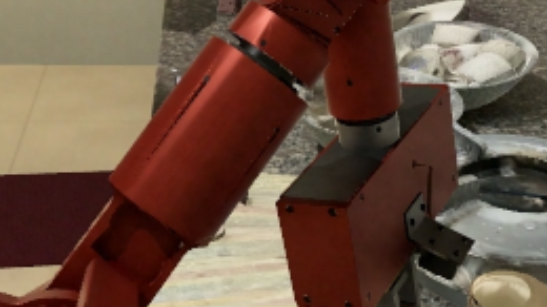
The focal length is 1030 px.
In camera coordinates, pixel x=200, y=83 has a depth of 0.499 meters.
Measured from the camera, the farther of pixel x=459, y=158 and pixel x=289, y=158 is pixel x=289, y=158.
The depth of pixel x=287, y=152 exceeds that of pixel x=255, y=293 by 0.221 meters.
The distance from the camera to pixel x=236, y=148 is 0.495 meters.
